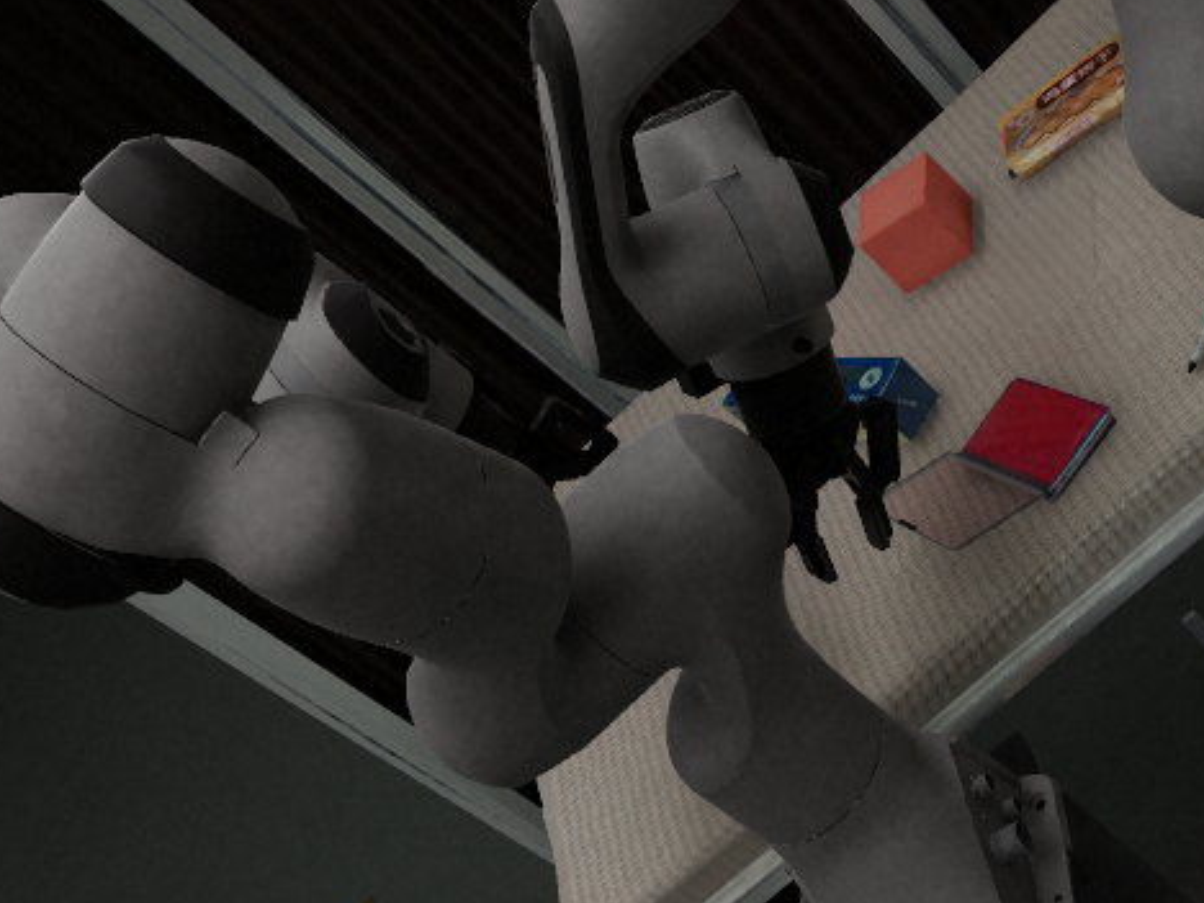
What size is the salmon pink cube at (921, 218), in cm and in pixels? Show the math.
Actual span ≈ 10.0 cm
Endpoints: (877, 263), (957, 183)
Apparent span = sqrt((957 - 877)^2 + (263 - 183)^2) = 113 px
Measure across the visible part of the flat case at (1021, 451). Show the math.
Actual span ≈ 15.7 cm
Endpoints: (924, 535), (1083, 398)
Apparent span = sqrt((1083 - 924)^2 + (535 - 398)^2) = 210 px
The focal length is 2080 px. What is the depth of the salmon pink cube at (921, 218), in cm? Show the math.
Distance = focal length * actual span / apparent span = 2080 * 10.0 / 113 = 184.1 cm
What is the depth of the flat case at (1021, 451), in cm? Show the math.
Distance = focal length * actual span / apparent span = 2080 * 15.7 / 210 = 155.5 cm
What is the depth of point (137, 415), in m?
0.886
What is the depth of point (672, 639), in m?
1.144
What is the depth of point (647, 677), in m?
1.163
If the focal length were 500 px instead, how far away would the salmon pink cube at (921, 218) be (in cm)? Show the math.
Distance = focal length * actual span / apparent span = 500 * 10.0 / 113 = 44.2 cm
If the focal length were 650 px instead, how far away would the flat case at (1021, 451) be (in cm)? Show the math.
Distance = focal length * actual span / apparent span = 650 * 15.7 / 210 = 48.6 cm
